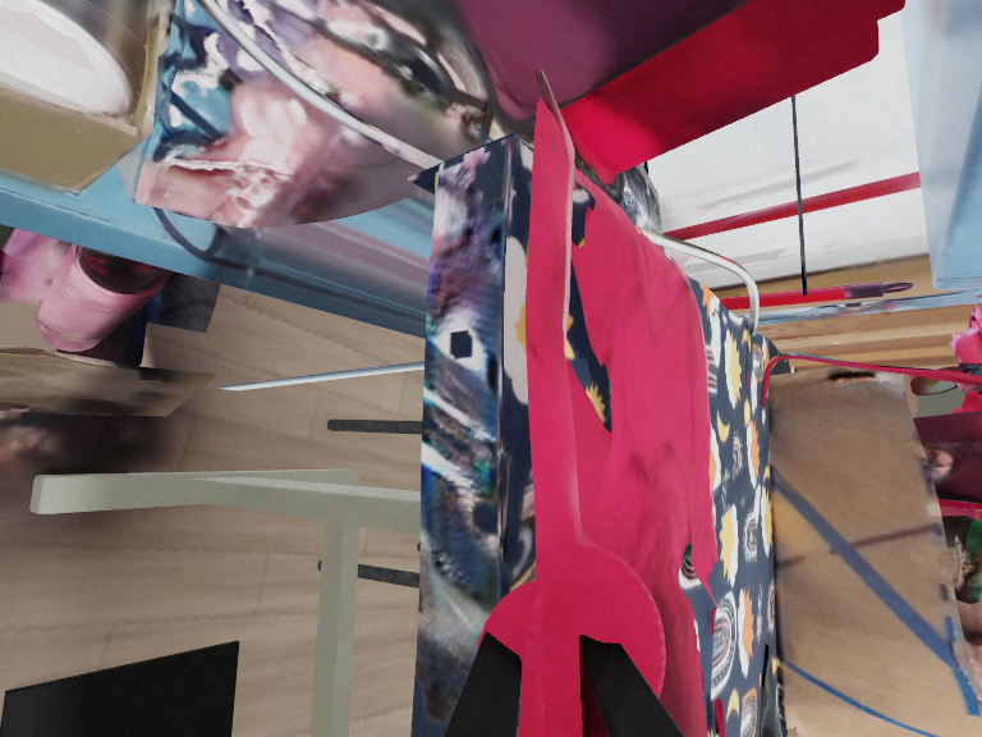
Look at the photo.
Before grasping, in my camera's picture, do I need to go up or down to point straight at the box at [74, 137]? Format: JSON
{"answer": "up"}
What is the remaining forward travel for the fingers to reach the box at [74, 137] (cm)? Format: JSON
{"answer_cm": 13.0}
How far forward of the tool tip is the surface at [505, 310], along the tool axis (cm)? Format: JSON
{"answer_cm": 5.9}
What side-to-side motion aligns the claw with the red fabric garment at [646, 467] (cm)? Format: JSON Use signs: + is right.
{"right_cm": 4.3}
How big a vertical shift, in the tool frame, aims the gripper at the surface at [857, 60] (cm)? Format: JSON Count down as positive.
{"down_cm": -10.9}
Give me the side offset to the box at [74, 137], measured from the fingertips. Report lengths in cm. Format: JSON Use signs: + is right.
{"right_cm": -15.1}
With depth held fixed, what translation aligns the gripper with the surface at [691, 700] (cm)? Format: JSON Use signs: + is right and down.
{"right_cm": 6.4, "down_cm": 10.6}
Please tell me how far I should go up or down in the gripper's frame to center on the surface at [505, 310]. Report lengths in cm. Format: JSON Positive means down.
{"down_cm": -4.1}
